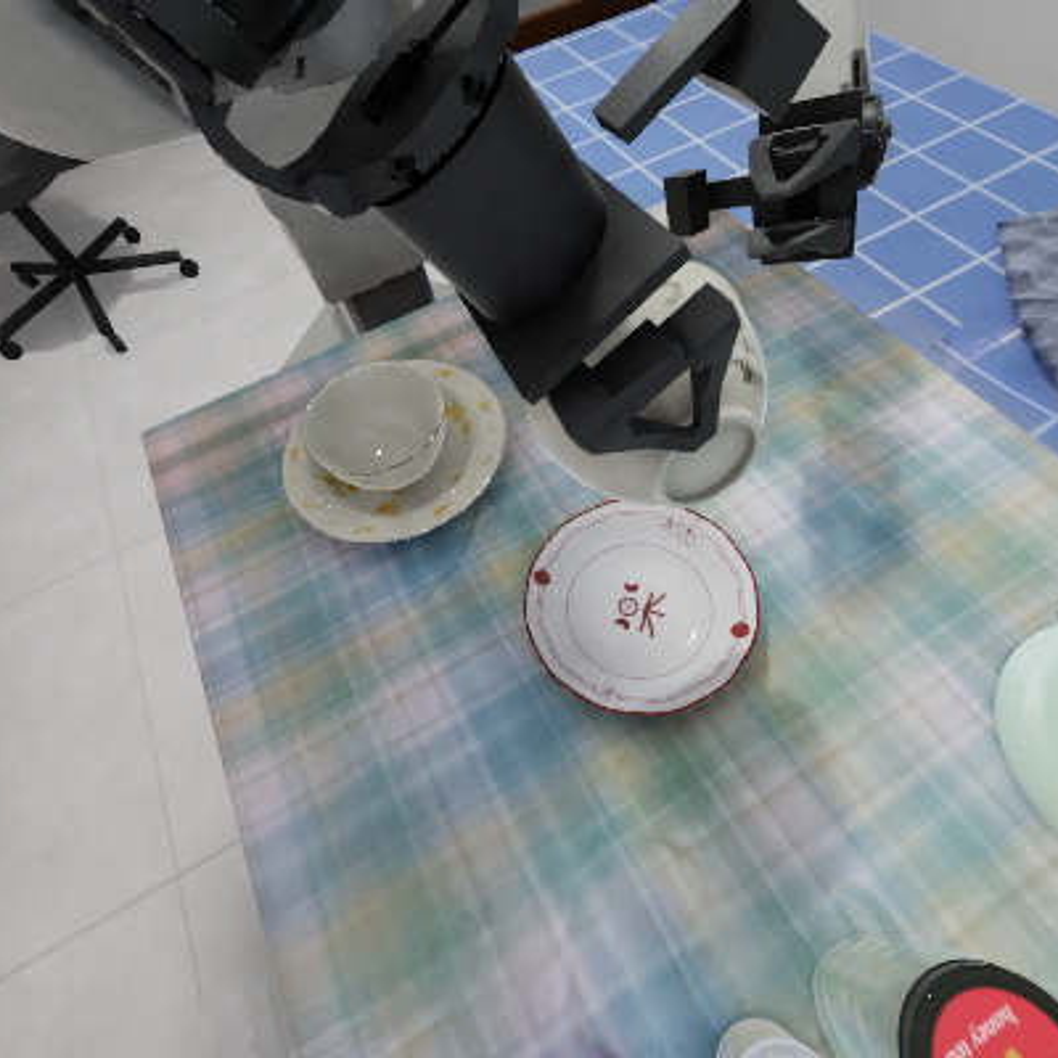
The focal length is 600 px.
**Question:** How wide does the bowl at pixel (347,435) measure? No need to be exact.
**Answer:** About 13cm

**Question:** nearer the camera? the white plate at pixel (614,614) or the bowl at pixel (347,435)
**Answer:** The white plate

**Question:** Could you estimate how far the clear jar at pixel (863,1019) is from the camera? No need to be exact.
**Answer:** About 28cm

